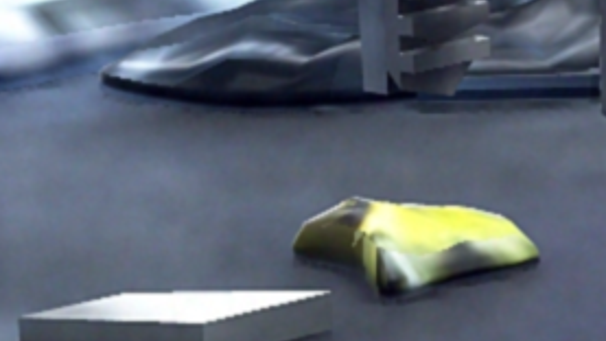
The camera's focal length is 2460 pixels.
[request] Let me know how far beyond the flat white block at pixel (86, 335) the dark bag at pixel (254, 44) sits along the viewing direction. Roughly is fine. Reply in plain English.
[reply] How much farther the dark bag at pixel (254, 44) is than the flat white block at pixel (86, 335) from the camera: 17 centimetres.
[request] State how much farther from the camera the point at (237, 90) is than the point at (405, 289). Roughly is fine. Reply in plain English.
[reply] The range offset of the point at (237, 90) beyond the point at (405, 289) is 14 centimetres.
[request] Which of these two is further from the camera: the point at (75, 171), the point at (165, 20)? Reply in plain English.
[reply] When the point at (75, 171) and the point at (165, 20) are compared by camera distance, the farther is the point at (165, 20).
